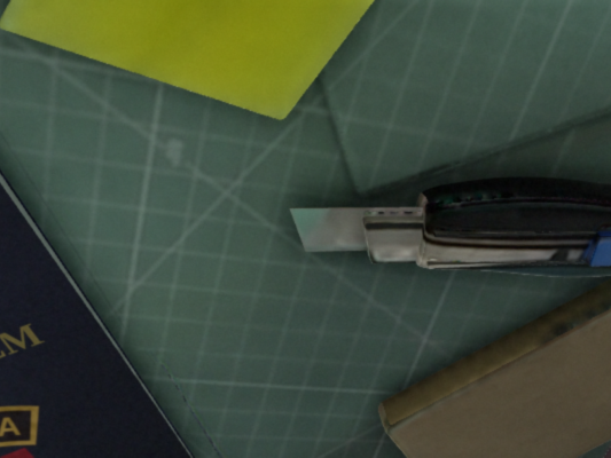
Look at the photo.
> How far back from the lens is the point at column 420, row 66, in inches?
Somewhere near 7.2 in.
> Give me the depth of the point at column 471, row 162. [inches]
Estimated at 7.9 in.
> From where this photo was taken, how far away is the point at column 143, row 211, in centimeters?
It's roughly 19.2 cm from the lens.
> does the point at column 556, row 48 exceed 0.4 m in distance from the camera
no
